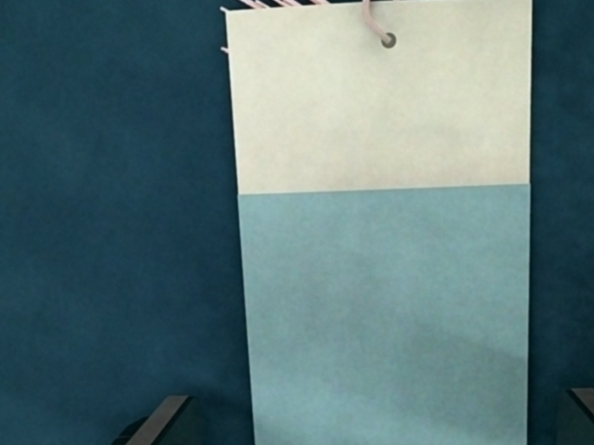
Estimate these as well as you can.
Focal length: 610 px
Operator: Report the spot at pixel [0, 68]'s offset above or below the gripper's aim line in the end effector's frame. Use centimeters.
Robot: The gripper should go 8.6 centimeters up.
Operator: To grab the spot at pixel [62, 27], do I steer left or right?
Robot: The answer is left.
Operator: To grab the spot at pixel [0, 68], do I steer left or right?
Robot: The answer is left.
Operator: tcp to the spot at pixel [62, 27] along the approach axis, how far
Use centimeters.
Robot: Roughly 0.5 centimeters ahead of the tips.
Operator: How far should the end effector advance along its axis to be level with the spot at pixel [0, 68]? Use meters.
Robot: The spot at pixel [0, 68] is 0.005 meters ahead.
